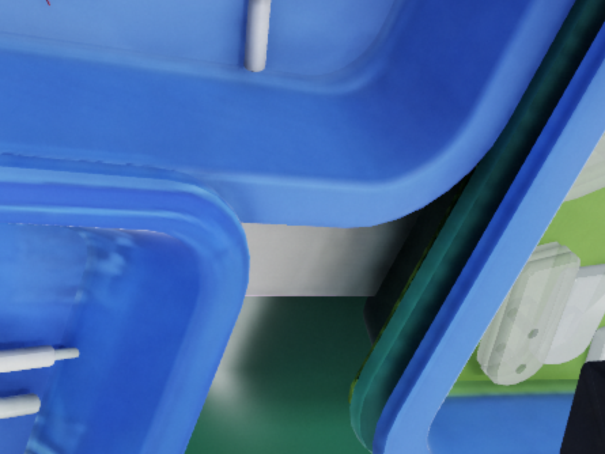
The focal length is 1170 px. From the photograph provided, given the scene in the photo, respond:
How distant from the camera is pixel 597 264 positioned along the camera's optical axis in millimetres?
382

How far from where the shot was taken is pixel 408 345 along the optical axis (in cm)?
33.2

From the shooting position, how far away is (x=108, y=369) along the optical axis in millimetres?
285

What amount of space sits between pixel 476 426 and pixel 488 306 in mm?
71

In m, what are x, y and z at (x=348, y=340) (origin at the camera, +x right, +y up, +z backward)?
(0.015, -0.038, -0.401)

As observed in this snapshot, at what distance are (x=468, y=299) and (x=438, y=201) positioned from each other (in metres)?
0.04

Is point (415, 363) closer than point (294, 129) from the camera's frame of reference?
No

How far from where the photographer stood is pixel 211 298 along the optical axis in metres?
0.27

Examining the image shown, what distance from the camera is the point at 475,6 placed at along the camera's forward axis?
28.5 centimetres

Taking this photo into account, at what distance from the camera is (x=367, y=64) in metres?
0.30

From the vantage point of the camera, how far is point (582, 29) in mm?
288

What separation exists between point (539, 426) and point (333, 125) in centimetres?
14.8

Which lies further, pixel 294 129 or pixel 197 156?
pixel 294 129

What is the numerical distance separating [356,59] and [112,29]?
71mm

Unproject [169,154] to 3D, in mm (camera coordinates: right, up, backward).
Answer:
(-29, 16, -253)

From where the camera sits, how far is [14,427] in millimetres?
295

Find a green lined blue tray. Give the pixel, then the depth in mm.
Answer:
(481, 443), 369 mm
